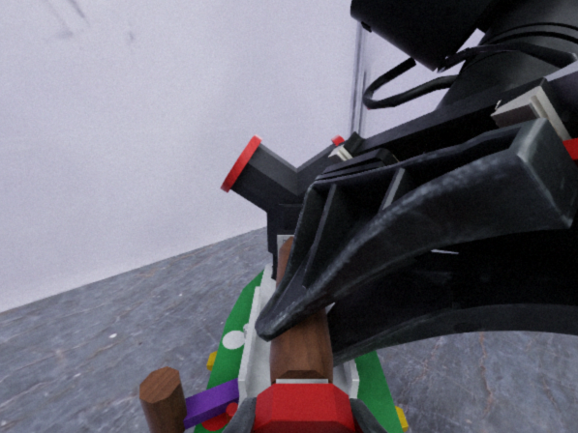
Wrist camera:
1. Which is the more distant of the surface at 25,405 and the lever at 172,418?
surface at 25,405
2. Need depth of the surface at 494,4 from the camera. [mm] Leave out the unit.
118
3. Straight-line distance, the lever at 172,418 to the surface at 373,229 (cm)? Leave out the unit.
14
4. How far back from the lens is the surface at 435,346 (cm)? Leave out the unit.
34
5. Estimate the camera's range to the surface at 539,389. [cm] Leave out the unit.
29
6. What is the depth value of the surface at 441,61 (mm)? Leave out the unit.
135
